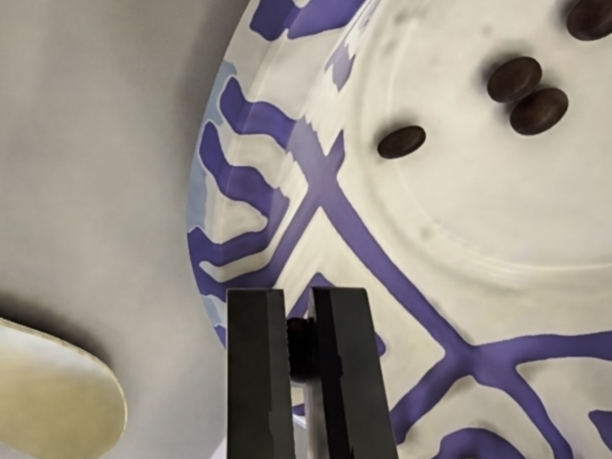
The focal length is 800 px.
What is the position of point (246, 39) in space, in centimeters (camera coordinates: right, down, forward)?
(-0.7, -2.2, 9.1)

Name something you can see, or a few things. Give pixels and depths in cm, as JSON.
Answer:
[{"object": "cream utensil", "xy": [60, 398], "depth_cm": 18.6}, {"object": "bean", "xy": [508, 76], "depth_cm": 13.3}]

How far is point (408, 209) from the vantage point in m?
0.16

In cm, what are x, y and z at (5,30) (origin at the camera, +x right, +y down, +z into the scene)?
(-4.9, -3.2, 12.5)

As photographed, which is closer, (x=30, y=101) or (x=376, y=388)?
(x=376, y=388)

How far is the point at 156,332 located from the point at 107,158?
49 millimetres

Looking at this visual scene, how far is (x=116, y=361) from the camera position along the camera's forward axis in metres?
0.18

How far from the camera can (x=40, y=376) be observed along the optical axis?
0.18 meters

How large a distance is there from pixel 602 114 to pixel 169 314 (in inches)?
3.75

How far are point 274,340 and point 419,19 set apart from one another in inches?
2.46

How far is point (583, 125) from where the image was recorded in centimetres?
14.7

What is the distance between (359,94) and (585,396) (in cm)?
8.0

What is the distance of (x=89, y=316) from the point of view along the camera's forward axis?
0.17 m

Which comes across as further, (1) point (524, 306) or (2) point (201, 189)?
(1) point (524, 306)

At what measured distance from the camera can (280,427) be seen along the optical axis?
0.09 m

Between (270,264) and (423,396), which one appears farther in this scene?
(423,396)

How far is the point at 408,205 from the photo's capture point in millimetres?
157

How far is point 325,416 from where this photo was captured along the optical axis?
87mm
